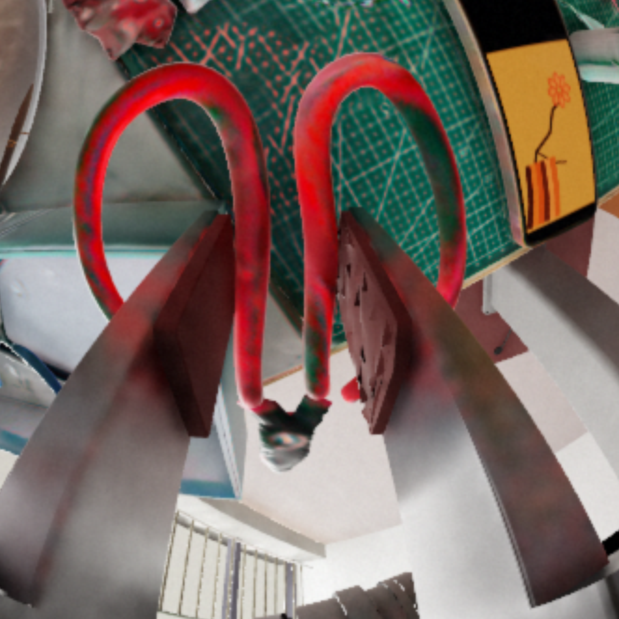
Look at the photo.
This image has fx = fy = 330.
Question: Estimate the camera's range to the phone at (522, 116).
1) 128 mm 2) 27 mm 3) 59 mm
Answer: 1)

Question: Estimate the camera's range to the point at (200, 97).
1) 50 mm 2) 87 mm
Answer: 1)

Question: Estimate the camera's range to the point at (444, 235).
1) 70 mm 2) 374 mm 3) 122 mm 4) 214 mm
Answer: 1)

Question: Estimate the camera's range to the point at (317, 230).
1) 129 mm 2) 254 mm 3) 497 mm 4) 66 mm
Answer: 4)

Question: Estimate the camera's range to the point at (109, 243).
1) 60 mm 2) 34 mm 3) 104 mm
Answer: 3)

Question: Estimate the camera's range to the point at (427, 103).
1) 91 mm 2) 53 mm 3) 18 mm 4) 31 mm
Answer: 2)

